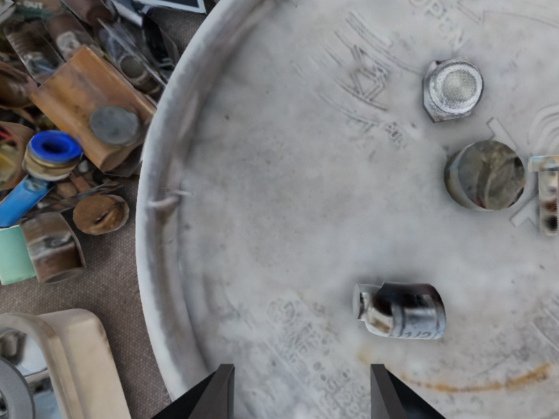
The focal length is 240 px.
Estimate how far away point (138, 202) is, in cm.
14.3
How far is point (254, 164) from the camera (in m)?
0.16
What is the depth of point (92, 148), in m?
0.14
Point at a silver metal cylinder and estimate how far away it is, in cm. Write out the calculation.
Pixel: (384, 315)
Edge pixels: (353, 308), (444, 312)
Apparent span = sqrt((444 - 353)^2 + (312 - 308)^2) = 91 px
True span: about 5.0 cm
Depth = focal length * true span / apparent span = 240 * 5.0 / 91 = 13.2 cm
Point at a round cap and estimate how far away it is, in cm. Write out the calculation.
Pixel: (479, 181)
Edge pixels: (484, 139), (484, 210)
Apparent span = 210 - 139 = 71 px
True span: about 4.3 cm
Depth = focal length * true span / apparent span = 240 * 4.3 / 71 = 14.5 cm
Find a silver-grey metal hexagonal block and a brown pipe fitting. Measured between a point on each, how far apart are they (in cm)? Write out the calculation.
Silver-grey metal hexagonal block: pixel (439, 92), depth: about 15.3 cm
Brown pipe fitting: pixel (58, 247), depth: about 15.3 cm
Offset across the image: about 26.3 cm
Depth offset = 15.3 - 15.3 = 0.0 cm
Total distance = sqrt(offset across the image^2 + depth offset^2) = sqrt(26.3^2 + 0.0^2) = 26.3 cm
